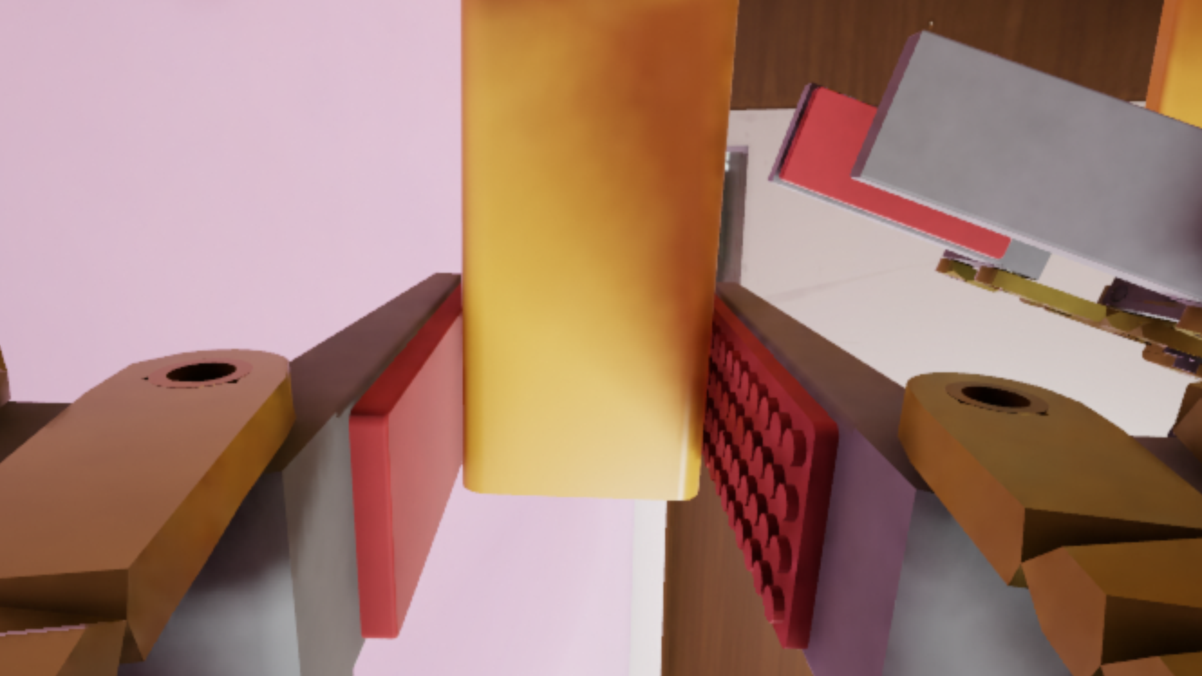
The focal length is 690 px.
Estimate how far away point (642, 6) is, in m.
0.077
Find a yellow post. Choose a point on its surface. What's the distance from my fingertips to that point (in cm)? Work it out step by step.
Where the fingertips would meet: pixel (584, 353), depth: about 10.9 cm
Yellow post: pixel (646, 17), depth: about 7.7 cm
Forward = object depth - fingertip depth = 7.7 - 10.9 = -3.2 cm
Right of the fingertips: about 0.7 cm
Down from the fingertips: about -3.9 cm
Straight-line distance = sqrt(forward^2 + right^2 + down^2) = sqrt((-3.2)^2 + 0.7^2 + (-3.9)^2) = 5.1 cm
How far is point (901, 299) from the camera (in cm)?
91.1
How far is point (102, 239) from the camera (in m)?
0.177
